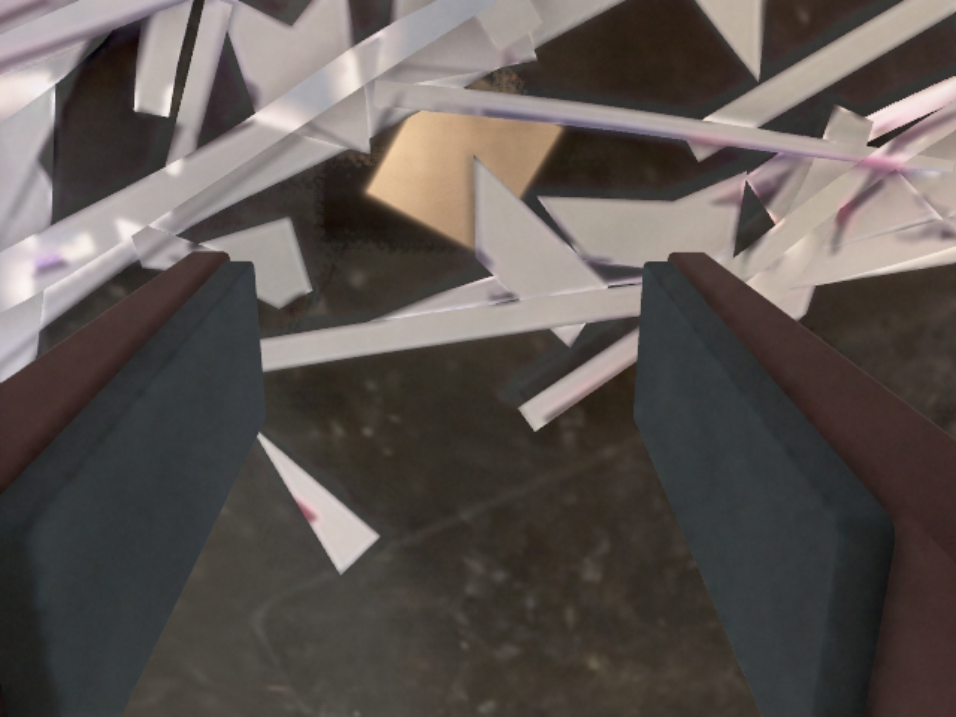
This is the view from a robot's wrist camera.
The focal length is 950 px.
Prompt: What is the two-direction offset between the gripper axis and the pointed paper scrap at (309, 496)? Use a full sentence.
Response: To line the gripper up with the pointed paper scrap at (309, 496), it should move 0.033m to the left and 0.066m down.

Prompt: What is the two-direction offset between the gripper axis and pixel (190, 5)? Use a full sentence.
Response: To line the gripper up with pixel (190, 5), it should move 0.051m to the left and 0.037m up.

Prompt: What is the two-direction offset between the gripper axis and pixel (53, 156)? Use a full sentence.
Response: To line the gripper up with pixel (53, 156), it should move 0.082m to the left and 0.009m up.

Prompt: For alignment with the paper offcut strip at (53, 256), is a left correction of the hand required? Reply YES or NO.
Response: YES

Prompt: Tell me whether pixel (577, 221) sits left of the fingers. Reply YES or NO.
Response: NO

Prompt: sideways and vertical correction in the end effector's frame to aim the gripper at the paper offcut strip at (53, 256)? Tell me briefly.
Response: You'd move 0.082m to the left and 0.011m down.

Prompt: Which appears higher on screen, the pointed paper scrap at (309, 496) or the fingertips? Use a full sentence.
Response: The fingertips are higher in the image.

